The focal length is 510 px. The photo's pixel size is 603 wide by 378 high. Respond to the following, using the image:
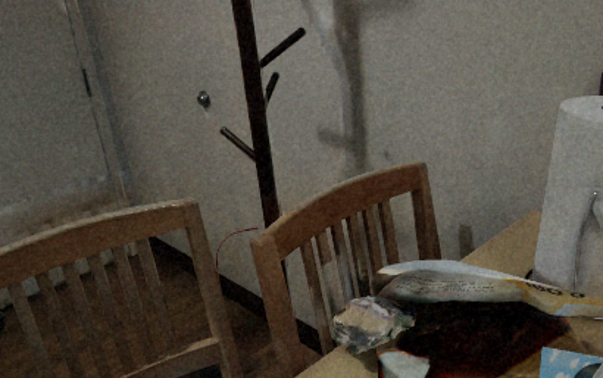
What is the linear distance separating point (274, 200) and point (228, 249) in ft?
3.108

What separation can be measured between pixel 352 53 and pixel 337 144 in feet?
0.863

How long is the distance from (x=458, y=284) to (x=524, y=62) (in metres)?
0.579

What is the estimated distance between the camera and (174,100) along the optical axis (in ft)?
6.903

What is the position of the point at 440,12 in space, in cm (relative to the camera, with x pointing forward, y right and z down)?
(109.1, 29.3, -37.1)

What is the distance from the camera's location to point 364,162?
139.9 centimetres

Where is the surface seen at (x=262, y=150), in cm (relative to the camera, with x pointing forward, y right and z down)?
(122.5, -9.2, -9.0)

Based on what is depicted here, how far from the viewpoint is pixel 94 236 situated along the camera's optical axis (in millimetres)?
965

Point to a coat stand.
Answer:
[243, 16]

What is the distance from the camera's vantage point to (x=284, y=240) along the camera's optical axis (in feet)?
2.877

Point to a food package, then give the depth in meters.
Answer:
[434,281], 0.602 meters

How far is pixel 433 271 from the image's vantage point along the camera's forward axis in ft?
2.119

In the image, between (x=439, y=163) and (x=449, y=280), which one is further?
(x=439, y=163)

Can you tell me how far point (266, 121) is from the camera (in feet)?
3.939

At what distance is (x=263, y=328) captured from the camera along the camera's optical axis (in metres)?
2.055

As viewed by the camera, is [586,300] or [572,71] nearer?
[586,300]

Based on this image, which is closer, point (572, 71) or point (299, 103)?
point (572, 71)

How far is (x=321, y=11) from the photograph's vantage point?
4.417ft

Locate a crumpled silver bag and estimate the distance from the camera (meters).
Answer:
[358, 333], 0.679 meters

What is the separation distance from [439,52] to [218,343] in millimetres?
788
